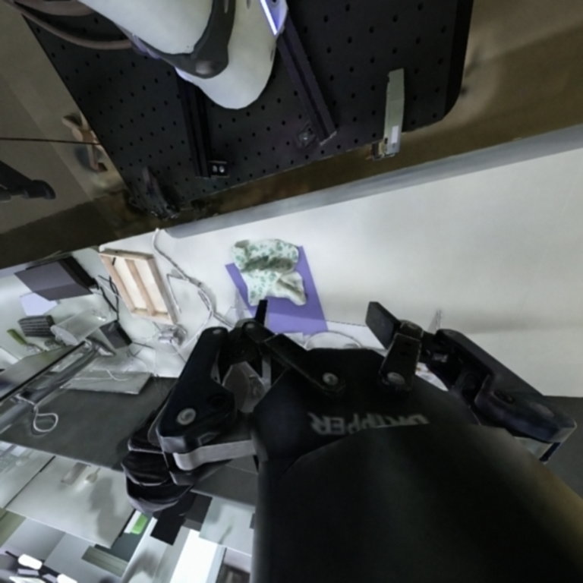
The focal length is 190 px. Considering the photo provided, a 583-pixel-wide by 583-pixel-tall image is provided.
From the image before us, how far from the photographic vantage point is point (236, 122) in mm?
348

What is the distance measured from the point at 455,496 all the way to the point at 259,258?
0.547 metres

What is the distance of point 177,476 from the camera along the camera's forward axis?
6.2 centimetres

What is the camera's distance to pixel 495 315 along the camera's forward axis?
0.507 metres

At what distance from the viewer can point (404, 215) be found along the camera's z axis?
0.422 m

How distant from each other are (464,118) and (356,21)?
3.042ft

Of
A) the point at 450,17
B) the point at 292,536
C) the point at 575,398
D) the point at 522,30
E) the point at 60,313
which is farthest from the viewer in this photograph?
the point at 60,313

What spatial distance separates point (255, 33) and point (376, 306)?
36.0 centimetres

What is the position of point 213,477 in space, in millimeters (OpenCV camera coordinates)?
(-268, 640, 646)

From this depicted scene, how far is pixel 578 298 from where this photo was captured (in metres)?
0.445

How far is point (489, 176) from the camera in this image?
0.360 m

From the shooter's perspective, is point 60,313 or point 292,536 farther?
point 60,313

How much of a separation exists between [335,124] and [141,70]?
14.07 inches

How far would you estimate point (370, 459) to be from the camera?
3.4cm

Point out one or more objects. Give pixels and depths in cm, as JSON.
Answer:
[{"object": "wooden tray", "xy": [145, 287], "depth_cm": 71.4}, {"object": "purple sheet", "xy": [311, 308], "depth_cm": 61.4}, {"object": "dark grey box", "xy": [58, 282], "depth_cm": 71.7}, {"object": "monitor", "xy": [45, 360], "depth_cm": 83.3}, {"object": "white cloth", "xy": [275, 257], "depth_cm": 53.3}]

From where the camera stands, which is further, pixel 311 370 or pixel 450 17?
pixel 450 17

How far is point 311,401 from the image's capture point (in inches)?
2.71

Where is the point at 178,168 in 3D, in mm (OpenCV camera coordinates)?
(-248, -270, 409)
